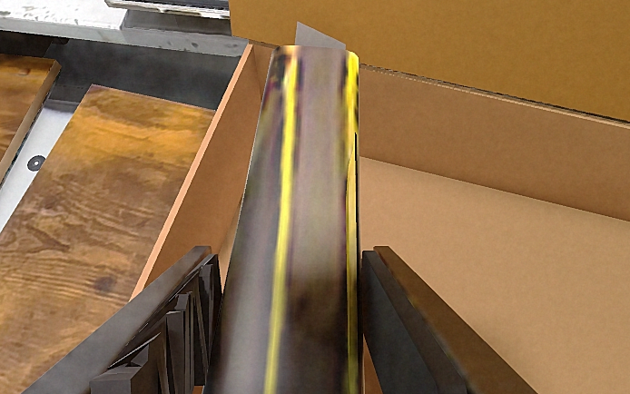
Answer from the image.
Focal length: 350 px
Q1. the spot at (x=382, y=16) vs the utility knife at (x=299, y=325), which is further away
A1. spot at (x=382, y=16)

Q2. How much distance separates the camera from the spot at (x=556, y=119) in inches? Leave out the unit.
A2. 6.7

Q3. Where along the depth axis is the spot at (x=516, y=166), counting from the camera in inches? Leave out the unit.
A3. 8.3

